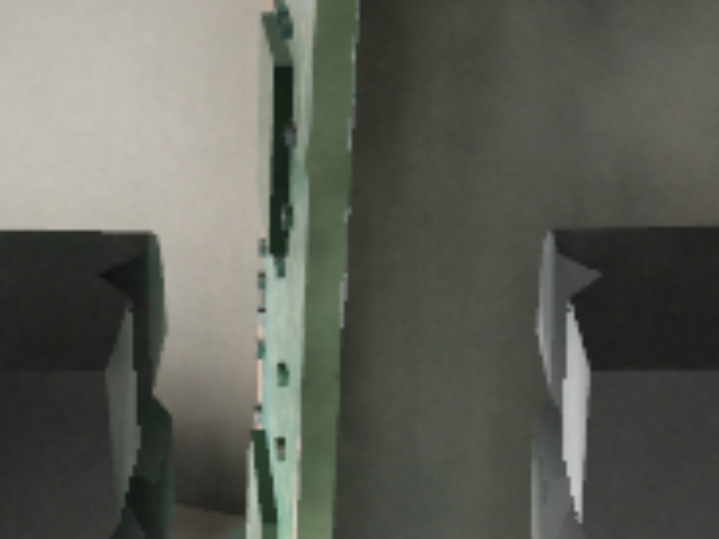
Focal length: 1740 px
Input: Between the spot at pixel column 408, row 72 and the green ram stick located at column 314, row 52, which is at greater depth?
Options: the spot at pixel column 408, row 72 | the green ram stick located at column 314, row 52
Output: the spot at pixel column 408, row 72
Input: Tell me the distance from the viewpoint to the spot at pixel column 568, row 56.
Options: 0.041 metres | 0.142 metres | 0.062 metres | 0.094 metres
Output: 0.094 metres
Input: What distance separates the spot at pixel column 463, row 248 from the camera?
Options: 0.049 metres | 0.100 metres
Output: 0.100 metres
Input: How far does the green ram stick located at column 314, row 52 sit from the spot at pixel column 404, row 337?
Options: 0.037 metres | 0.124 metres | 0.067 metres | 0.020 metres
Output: 0.037 metres
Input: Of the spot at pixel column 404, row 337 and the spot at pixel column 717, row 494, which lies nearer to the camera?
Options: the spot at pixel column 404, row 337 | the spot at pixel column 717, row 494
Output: the spot at pixel column 717, row 494
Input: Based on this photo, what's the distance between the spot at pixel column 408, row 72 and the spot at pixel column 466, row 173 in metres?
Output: 0.007 metres
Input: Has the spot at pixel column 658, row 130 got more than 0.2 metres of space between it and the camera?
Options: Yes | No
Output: No
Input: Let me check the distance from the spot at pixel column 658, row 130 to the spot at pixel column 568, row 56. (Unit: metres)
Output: 0.006 metres
